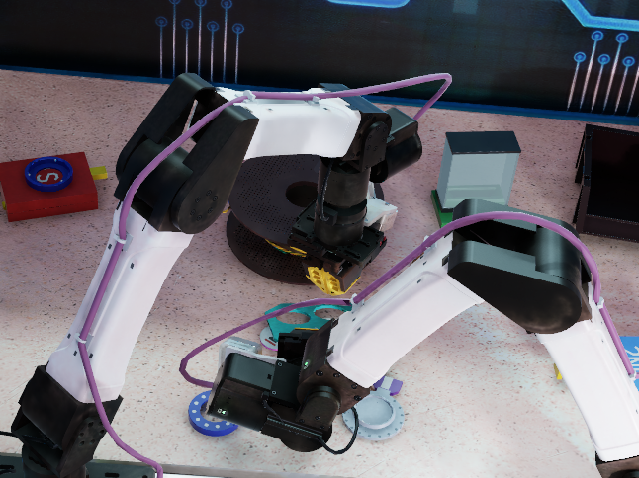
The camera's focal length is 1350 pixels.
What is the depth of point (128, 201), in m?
1.240
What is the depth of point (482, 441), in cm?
154.9
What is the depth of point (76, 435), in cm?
131.8
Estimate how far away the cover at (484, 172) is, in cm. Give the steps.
Real span ≈ 10.0 cm
Edges: (440, 172), (515, 172)
Apparent span = 515 - 440 = 75 px
Depth = focal length × real span / apparent span = 1350 × 10.0 / 75 = 180.0 cm
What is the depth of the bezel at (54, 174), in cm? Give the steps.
Real span ≈ 6.0 cm
Edges: (24, 174), (72, 174)
Apparent span = 72 - 24 = 48 px
Depth = focal length × real span / apparent span = 1350 × 6.0 / 48 = 168.8 cm
